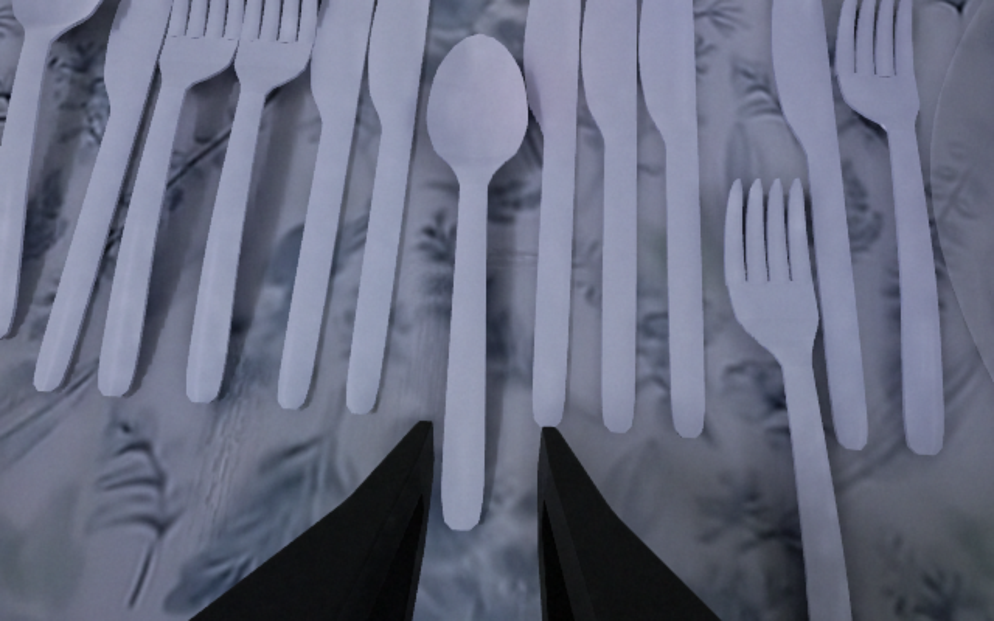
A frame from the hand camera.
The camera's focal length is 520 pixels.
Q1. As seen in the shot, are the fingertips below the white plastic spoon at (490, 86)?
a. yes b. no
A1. a

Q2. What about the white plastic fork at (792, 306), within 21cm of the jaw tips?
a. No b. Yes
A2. b

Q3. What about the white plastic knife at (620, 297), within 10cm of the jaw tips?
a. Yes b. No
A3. a

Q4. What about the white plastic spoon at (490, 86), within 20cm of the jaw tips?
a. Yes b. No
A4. a

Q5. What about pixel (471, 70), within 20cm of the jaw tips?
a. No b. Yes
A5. b

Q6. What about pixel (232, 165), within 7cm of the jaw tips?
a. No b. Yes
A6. a

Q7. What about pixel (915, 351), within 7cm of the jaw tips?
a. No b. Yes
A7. a

